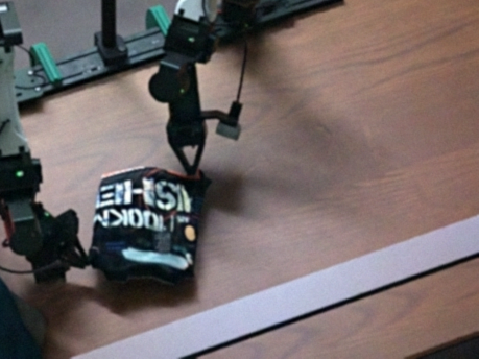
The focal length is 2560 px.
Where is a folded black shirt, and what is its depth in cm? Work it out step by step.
Location: (160, 202)
Edges: (94, 215), (198, 231)
Size in the image = √((198 - 94)² + (231 - 215)²) = 105 px
True size ≈ 18.1 cm
Distance from the camera = focal length × true size / size in the image = 2560 × 18.1 / 105 = 441.3 cm
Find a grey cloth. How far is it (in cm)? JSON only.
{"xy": [36, 322], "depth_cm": 435.6}
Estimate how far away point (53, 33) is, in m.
5.68
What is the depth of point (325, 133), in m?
4.61
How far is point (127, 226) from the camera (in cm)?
440.2
